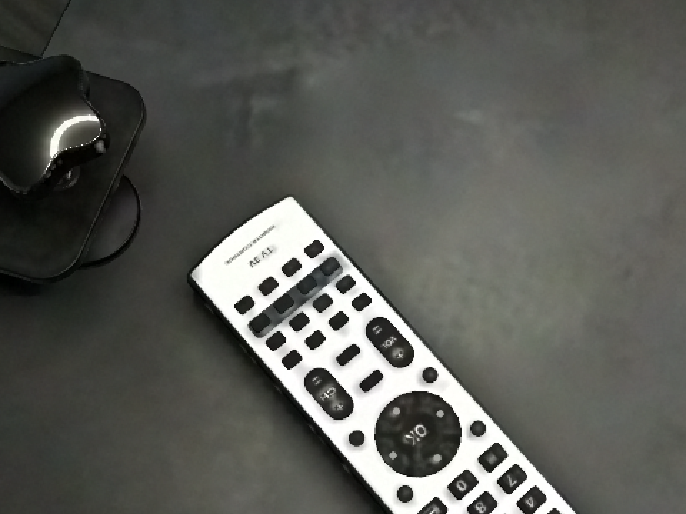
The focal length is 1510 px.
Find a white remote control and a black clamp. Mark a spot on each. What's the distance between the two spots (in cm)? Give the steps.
White remote control: at (452, 510), depth: about 50.8 cm
Black clamp: at (37, 120), depth: about 47.7 cm
Offset in the image plane: about 18.5 cm
Depth offset = 50.8 - 47.7 = 3.1 cm
Total distance = sqrt(offset in the image plane^2 + depth offset^2) = sqrt(18.5^2 + 3.1^2) = 18.8 cm
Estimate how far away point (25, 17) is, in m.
1.506
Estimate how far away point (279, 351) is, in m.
0.526
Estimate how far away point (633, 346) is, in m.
0.559
